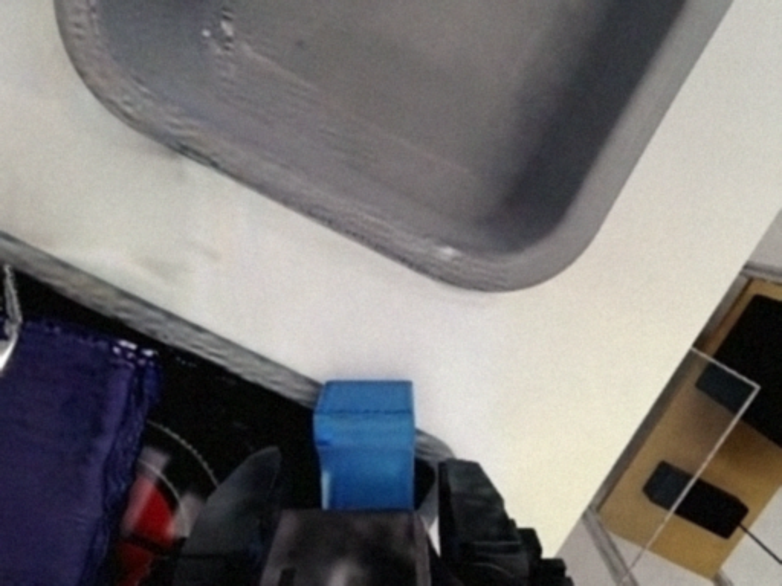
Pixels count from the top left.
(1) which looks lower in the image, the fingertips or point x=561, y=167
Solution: the fingertips
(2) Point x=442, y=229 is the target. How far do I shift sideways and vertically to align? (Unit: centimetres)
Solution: 2.6cm to the right / 7.6cm up
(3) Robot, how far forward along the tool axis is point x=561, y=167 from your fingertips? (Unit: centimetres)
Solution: 4.1cm
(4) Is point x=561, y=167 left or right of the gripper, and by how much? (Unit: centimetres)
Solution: 6.7cm to the right
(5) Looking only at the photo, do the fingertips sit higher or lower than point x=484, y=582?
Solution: higher
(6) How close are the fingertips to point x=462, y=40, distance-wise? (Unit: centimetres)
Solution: 17.7cm
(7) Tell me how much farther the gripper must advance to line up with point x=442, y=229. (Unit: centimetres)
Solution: 3.6cm
